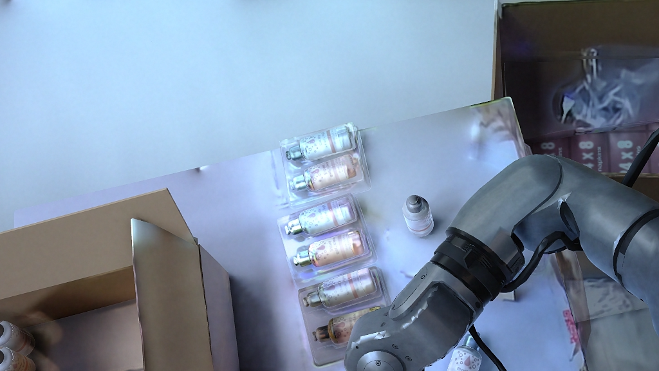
Looking at the pale peach bottle located at 329,249, how wide is it? I need it in meters. Format: JSON
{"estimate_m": 0.027}
Please estimate the real-world length of the pale peach bottle located at 329,249, taking its longest visible dimension. I need it in meters. Format: JSON
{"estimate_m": 0.060}
What's the as-the-crow-flies distance from the white bottle located at 317,142 to the pale peach bottle located at 329,249? I need it in meters. Format: JSON
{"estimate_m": 0.130}
Compute the depth of the white bottle located at 317,142 in camera coordinates. I need it in meters. Format: JSON
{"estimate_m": 1.013}
